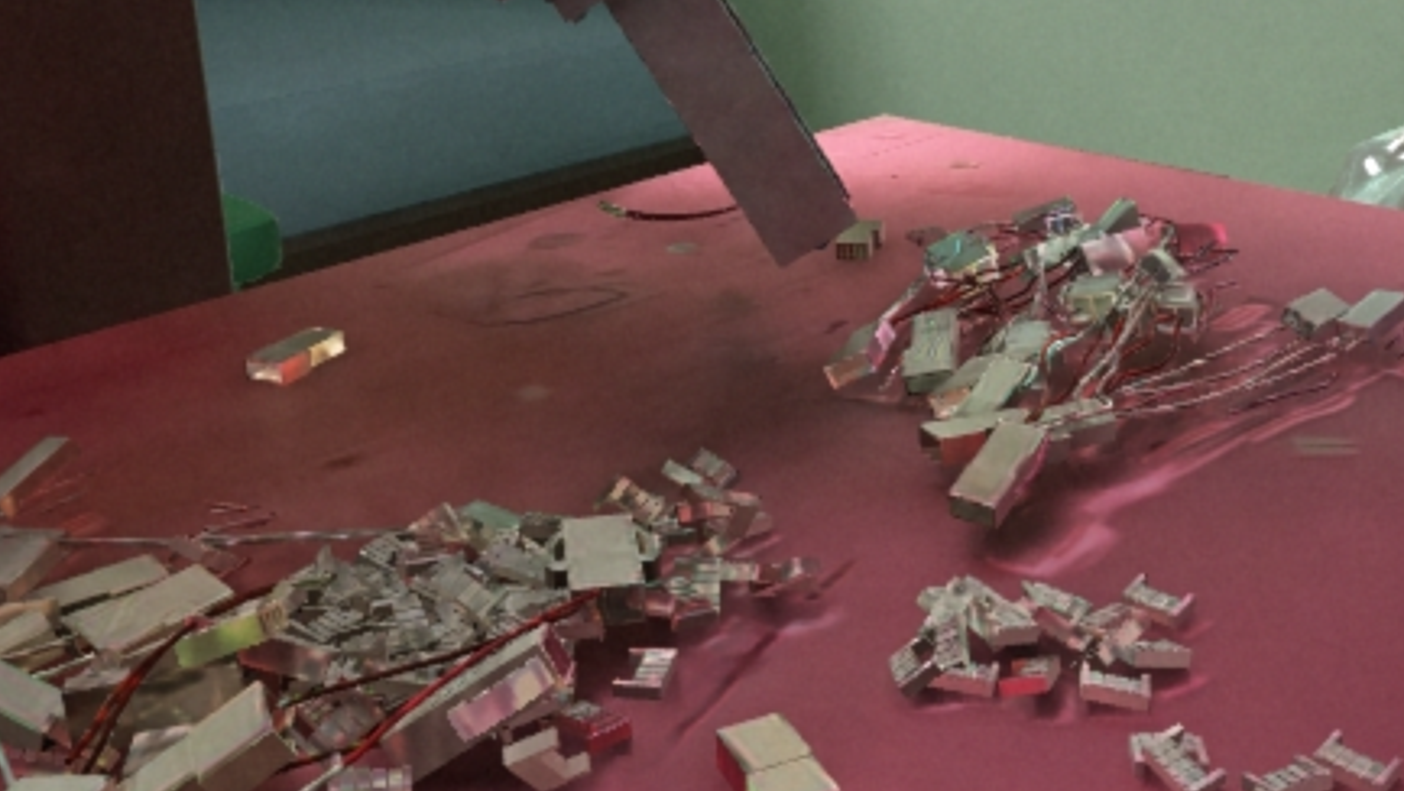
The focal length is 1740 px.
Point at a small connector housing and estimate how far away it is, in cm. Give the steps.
Pixel: (316, 351)
Edge pixels: (249, 379), (343, 332)
Apparent span = √((343 - 249)² + (379 - 332)²) = 105 px
Real span ≈ 2.7 cm
Distance from the camera = focal length × real span / apparent span = 1740 × 2.7 / 105 = 44.7 cm
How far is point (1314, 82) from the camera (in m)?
2.094
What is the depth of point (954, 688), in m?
0.294
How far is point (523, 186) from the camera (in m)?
2.270
